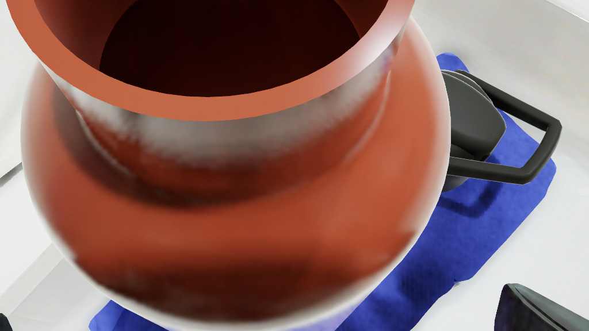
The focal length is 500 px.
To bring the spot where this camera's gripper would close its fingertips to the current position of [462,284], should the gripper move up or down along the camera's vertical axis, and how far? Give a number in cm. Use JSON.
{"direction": "down", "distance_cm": 2.5}

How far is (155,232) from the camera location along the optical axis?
2.55 inches

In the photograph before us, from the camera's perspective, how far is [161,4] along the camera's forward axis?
0.103 meters

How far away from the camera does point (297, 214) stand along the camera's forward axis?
65 mm

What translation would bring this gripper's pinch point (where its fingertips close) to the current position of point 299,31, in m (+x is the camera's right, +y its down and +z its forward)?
(0.008, -0.063, 0.017)

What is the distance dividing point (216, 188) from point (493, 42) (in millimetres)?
250

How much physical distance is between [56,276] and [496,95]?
0.198 metres

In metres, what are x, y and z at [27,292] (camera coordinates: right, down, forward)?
(-0.097, 0.047, 0.183)

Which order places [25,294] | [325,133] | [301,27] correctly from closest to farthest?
[325,133]
[301,27]
[25,294]

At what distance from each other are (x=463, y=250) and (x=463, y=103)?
0.225 feet

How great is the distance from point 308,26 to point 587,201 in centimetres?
21.5

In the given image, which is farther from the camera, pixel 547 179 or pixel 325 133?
pixel 547 179

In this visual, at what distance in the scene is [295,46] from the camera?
121mm

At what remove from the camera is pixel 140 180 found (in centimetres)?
6.4

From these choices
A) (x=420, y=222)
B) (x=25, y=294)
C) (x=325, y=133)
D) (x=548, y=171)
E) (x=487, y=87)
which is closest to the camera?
(x=325, y=133)

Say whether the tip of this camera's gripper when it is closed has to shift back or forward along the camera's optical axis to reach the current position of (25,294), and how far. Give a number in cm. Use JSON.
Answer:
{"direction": "forward", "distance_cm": 8.4}

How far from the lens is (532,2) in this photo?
0.815 feet

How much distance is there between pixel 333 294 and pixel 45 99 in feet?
0.165

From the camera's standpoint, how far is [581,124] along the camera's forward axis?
0.267 metres

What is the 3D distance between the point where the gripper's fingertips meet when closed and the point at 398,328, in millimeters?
136

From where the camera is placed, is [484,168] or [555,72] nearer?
[484,168]

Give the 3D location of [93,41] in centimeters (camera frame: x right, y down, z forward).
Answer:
(-2.8, -1.8, 7.0)

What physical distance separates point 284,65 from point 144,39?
37 millimetres

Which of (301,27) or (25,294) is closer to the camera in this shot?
(301,27)

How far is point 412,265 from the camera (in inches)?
9.03

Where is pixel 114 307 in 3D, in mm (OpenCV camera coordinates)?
(-77, 61, 214)

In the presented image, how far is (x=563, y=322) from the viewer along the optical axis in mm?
83
